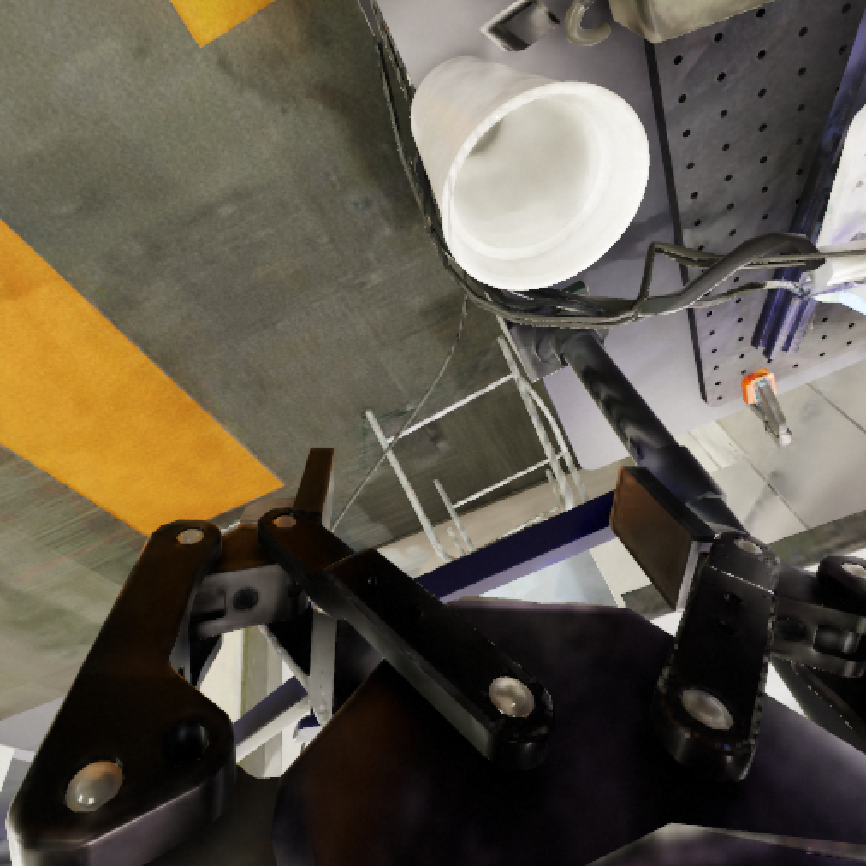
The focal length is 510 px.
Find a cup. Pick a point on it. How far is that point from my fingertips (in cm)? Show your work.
Where the fingertips would meet: at (468, 468), depth ≈ 16.9 cm
Cup: at (510, 226), depth ≈ 27.7 cm
Forward = object depth - fingertip depth = 27.7 - 16.9 = 10.8 cm
Right of the fingertips ≈ 4.3 cm
Down from the fingertips ≈ -10.7 cm
Total distance = √(forward² + right² + down²) = √(10.8² + 4.3² + (-10.7)²) = 15.8 cm
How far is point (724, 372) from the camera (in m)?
0.511
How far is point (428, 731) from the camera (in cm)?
6.8
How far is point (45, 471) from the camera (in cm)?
166.3
